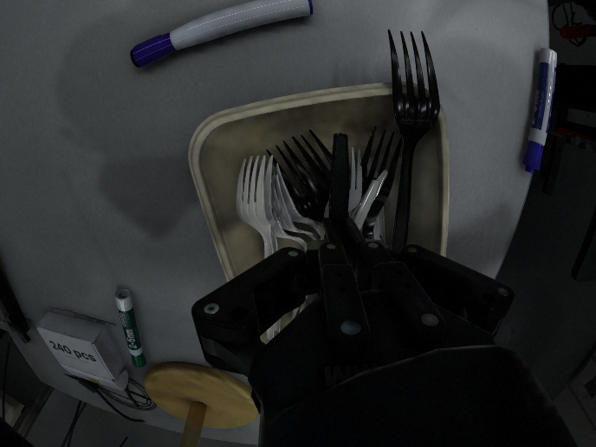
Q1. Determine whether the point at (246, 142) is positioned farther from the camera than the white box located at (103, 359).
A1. no

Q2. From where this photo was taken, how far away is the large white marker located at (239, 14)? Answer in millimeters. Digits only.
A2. 137

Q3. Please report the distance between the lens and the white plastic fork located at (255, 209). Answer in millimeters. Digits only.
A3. 173

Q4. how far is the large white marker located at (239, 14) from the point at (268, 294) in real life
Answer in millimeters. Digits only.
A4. 165

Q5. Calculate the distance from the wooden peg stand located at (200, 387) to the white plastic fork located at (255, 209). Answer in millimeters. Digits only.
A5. 257

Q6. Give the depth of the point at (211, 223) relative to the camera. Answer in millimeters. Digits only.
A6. 159

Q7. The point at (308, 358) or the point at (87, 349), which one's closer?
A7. point at (308, 358)

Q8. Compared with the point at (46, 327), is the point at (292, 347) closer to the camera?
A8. yes

